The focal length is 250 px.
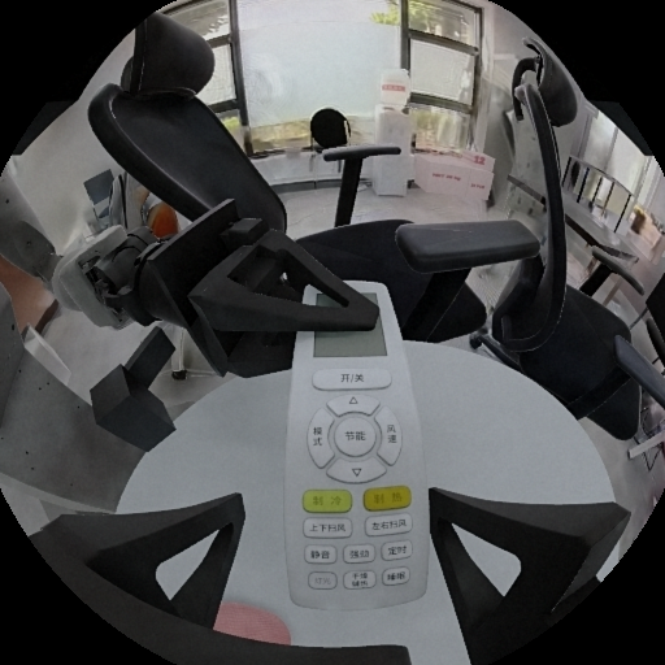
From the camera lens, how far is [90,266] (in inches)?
5.74

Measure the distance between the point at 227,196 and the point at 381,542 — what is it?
1.805 ft

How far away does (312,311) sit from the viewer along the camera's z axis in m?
0.114

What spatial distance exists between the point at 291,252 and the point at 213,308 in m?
0.053

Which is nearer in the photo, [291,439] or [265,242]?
[291,439]

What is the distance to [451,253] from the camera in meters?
0.273

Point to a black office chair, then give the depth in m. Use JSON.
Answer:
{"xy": [566, 360], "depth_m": 0.427}

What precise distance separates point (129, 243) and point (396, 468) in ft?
0.807

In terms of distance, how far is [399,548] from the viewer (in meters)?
0.058

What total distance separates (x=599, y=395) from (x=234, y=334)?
667 millimetres

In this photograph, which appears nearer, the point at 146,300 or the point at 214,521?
the point at 214,521

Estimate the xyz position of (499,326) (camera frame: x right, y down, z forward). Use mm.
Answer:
(477, -17, 616)

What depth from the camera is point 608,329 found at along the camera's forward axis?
46.0 centimetres

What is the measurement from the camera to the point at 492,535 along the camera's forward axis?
0.133ft

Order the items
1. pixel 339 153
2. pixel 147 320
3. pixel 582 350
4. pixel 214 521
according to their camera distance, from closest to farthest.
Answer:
pixel 214 521, pixel 147 320, pixel 582 350, pixel 339 153

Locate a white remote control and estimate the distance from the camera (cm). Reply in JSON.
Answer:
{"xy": [378, 444], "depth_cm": 8.3}

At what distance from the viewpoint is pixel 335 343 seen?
0.369 ft

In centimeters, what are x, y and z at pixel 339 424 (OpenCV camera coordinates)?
(0.3, 3.3, 8.8)

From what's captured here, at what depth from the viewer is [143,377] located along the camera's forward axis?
0.369ft
